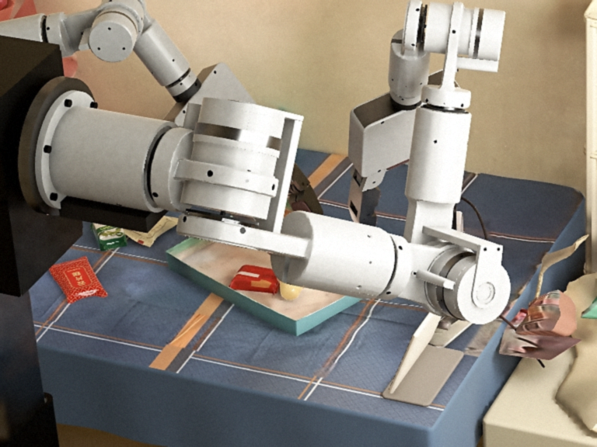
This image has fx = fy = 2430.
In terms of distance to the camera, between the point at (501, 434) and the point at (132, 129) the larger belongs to the point at (501, 434).
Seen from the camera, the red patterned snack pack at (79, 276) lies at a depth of 369 cm.
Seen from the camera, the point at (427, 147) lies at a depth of 315 cm.
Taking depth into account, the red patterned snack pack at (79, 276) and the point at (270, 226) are 77 cm apart.
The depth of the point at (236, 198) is 291 cm.
